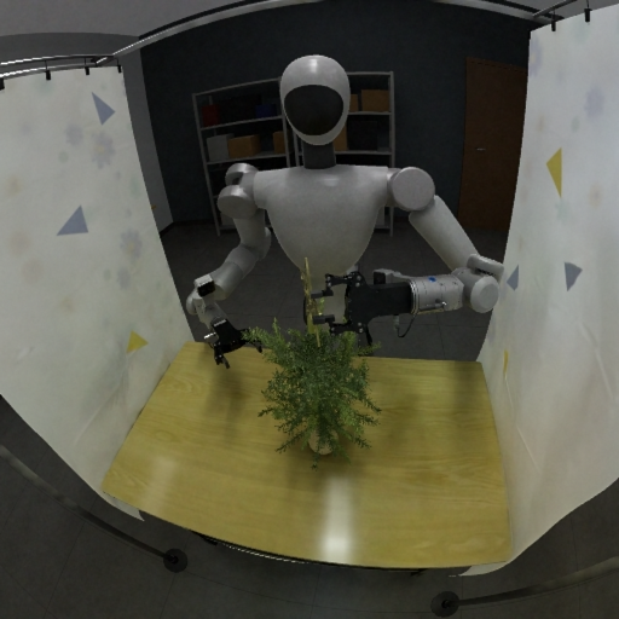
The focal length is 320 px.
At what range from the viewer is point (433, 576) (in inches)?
35.01

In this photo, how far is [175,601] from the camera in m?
0.833

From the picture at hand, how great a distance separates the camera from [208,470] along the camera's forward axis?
0.671 meters

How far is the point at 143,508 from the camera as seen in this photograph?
1.894 ft

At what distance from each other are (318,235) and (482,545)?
2.611 ft

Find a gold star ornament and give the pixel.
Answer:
[313,305]

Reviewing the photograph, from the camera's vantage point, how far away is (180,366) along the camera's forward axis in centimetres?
96.7

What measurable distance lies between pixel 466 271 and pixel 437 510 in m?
0.503

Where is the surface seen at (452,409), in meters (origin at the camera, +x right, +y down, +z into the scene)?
(0.384, 0.267, 0.758)

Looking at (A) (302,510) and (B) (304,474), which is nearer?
(A) (302,510)

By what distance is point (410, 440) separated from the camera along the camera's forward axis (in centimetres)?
70.2

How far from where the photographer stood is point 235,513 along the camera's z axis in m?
0.583

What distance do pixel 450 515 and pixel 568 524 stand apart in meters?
1.148

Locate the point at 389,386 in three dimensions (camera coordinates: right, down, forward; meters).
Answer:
(0.226, 0.215, 0.849)

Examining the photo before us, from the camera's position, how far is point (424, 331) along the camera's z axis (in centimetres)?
210.0

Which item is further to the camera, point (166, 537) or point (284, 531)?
point (166, 537)

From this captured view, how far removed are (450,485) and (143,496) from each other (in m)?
0.728

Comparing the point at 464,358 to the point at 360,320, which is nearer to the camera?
the point at 360,320
